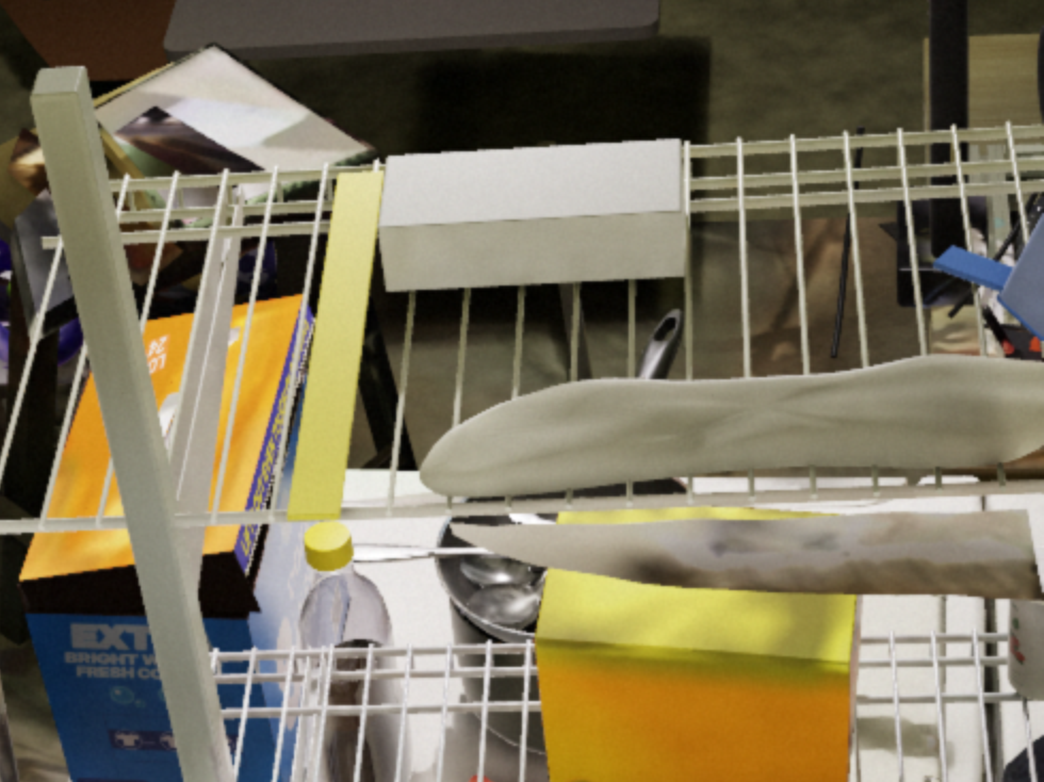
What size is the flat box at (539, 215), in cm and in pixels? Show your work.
Real span ≈ 16.0 cm
Endpoints: (377, 225), (685, 207)
Span in pixels = √((685 - 377)² + (225 - 207)²) = 309 px
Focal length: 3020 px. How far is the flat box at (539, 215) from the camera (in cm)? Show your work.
Distance from the camera = focal length · real span / span in pixels = 3020 · 16.0 / 309 = 156.4 cm
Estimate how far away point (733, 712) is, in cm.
174.7
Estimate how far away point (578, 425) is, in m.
1.476
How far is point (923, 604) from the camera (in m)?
2.344
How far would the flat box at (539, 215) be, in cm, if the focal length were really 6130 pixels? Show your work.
Distance from the camera = focal length · real span / span in pixels = 6130 · 16.0 / 309 = 317.4 cm
